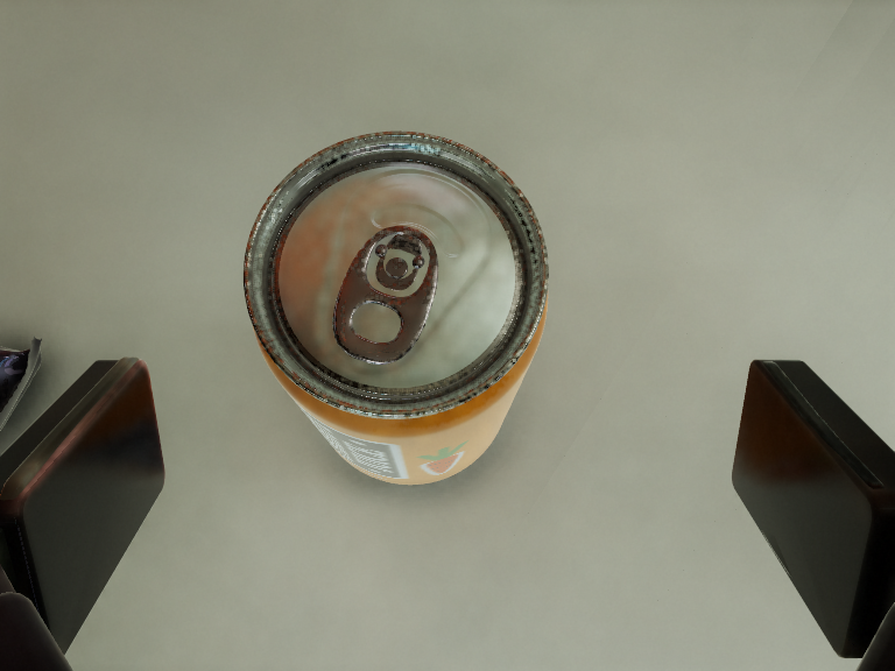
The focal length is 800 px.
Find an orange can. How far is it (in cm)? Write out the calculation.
Pixel: (435, 348)
Opposite edges: (298, 165), (506, 413)
Size in pixels = sqrt((506 - 298)^2 + (413 - 165)^2) = 324 px
Real size: about 6.1 cm
Distance = focal length * real size / size in pixels = 800 * 6.1 / 324 = 15.1 cm
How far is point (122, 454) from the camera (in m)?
0.105
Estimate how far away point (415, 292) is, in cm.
14.0
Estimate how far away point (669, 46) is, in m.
0.275
